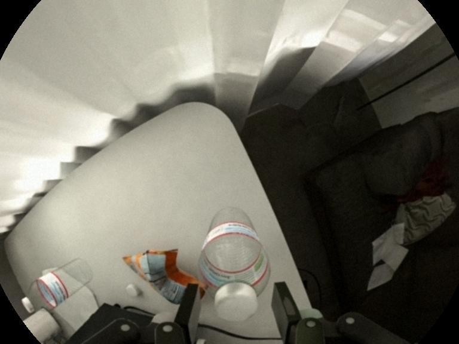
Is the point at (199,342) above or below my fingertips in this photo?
Below.

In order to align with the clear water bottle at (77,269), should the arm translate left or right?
Left.

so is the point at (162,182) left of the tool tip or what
Yes.

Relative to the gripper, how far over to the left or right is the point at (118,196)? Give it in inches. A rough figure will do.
Left by 8 in.

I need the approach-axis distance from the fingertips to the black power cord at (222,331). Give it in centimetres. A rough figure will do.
Approximately 14 cm.

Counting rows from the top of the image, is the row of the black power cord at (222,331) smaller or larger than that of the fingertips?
Larger.

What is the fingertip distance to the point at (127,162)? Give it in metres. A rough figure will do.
Approximately 0.28 m.

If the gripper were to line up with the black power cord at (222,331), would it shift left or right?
Left.

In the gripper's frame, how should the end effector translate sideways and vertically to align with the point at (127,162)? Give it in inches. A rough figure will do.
Left by 7 in and up by 4 in.

